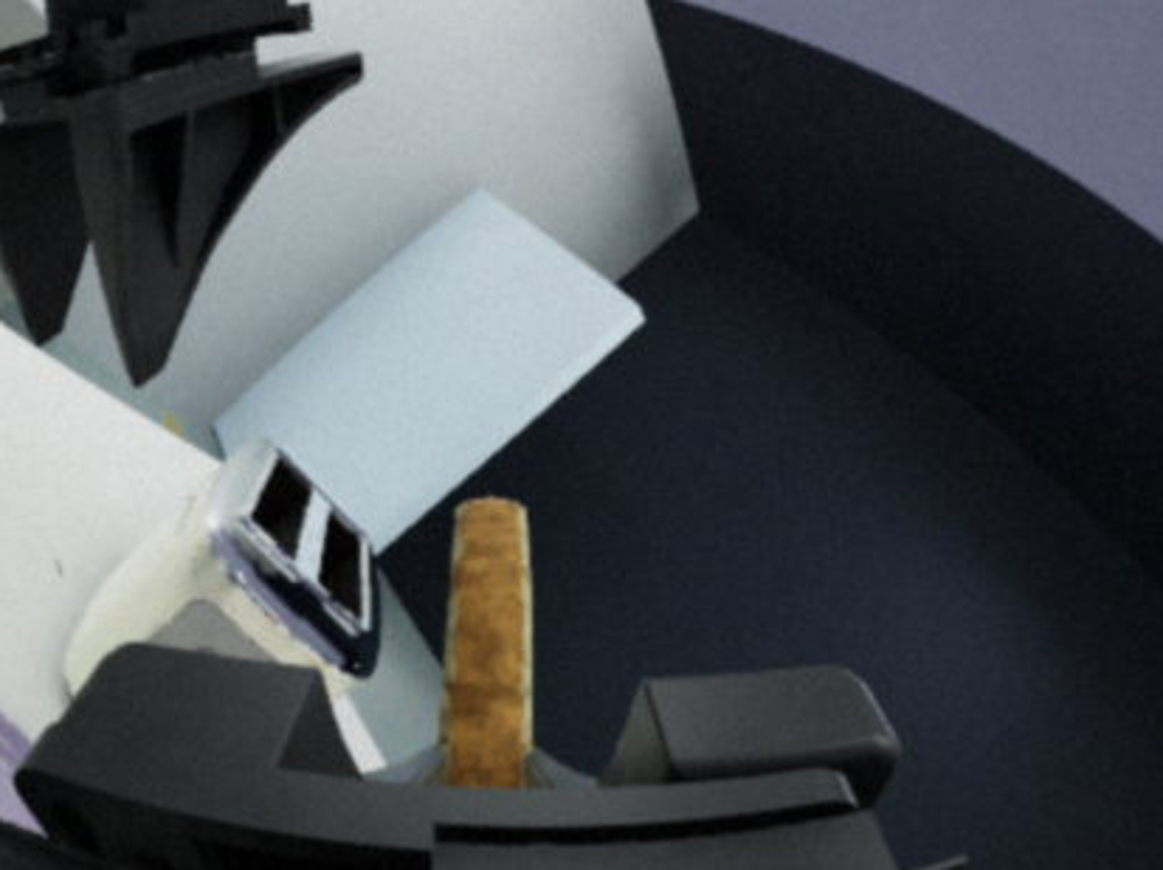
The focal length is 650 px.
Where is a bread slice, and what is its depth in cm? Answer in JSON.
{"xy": [491, 753], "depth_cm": 12.4}
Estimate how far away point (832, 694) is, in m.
0.043
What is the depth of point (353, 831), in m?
0.032
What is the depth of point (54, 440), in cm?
52.6
